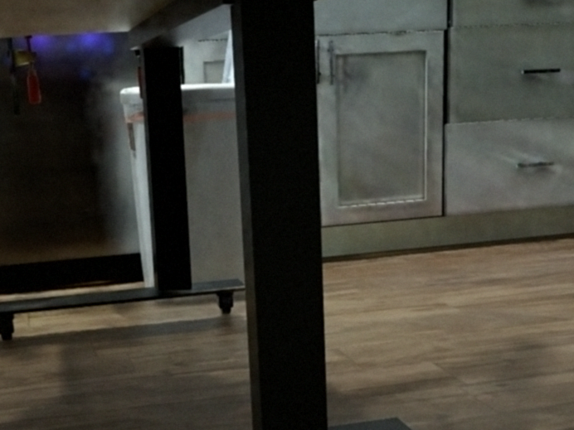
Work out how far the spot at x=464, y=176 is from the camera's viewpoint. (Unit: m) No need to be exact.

2.9

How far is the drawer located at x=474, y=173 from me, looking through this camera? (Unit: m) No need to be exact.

2.9

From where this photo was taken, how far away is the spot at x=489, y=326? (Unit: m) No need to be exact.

2.1

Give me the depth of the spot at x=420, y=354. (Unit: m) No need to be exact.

1.9

